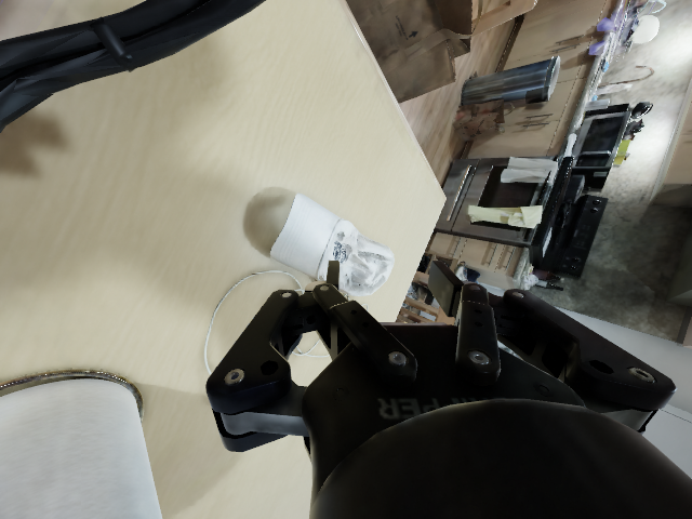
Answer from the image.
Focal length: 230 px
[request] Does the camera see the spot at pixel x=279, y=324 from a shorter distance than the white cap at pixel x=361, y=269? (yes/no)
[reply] Yes
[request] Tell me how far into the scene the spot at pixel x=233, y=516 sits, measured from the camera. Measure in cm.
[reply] Maybe 44 centimetres.
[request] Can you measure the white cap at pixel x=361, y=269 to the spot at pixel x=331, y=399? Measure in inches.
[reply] That's roughly 15 inches.
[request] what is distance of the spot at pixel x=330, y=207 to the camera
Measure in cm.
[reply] Close to 41 centimetres.
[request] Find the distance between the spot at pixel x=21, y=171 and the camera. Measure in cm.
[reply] The spot at pixel x=21, y=171 sits about 18 centimetres away.
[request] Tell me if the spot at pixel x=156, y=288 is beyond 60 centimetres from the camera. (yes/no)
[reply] No
